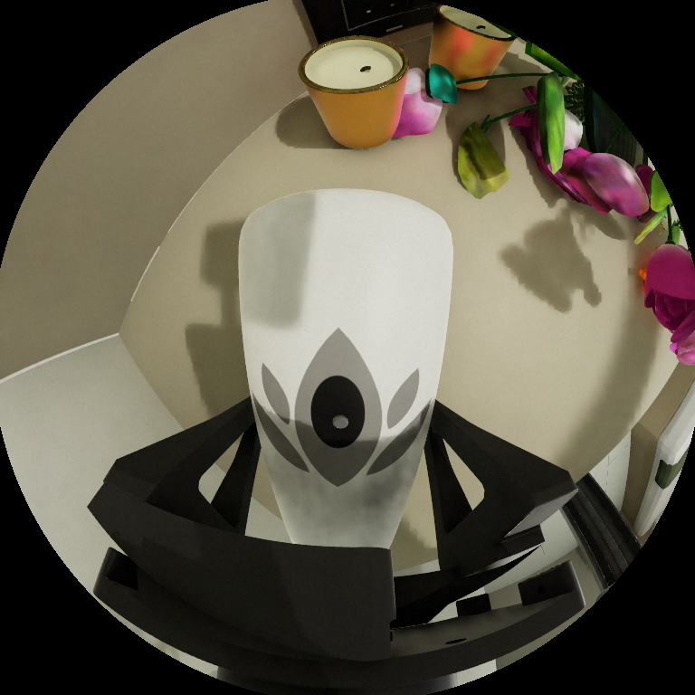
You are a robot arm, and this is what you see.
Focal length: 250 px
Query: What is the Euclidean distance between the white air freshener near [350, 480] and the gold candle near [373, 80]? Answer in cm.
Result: 17
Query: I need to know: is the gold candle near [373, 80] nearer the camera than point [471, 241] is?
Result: Yes.
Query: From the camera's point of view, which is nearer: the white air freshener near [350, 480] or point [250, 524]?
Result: white air freshener near [350, 480]
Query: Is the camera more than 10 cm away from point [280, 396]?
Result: No.
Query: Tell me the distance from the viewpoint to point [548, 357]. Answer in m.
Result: 0.14
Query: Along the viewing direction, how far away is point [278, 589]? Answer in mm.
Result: 25
